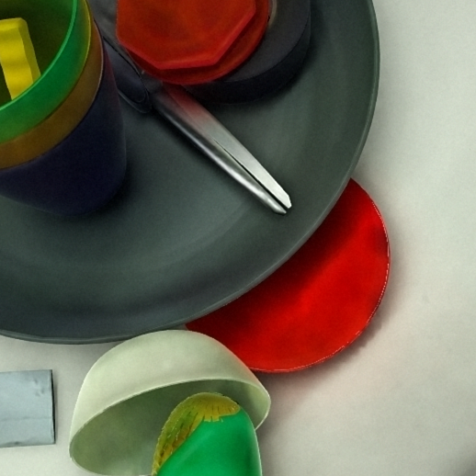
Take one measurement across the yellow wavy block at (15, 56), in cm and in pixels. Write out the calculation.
Physical size ≈ 1.4 cm
Endpoints: (0, 61), (34, 51)
Size in pixels = √((34 - 0)² + (61 - 51)²) = 35 px
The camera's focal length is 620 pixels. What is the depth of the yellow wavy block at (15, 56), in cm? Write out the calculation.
Depth = focal length × physical size / size in pixels = 620 × 1.4 / 35 = 24.8 cm
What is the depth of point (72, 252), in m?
0.29
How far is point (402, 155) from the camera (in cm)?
29.6
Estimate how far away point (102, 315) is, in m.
0.27
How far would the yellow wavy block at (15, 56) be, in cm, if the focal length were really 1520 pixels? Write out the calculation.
Depth = focal length × physical size / size in pixels = 1520 × 1.4 / 35 = 60.8 cm
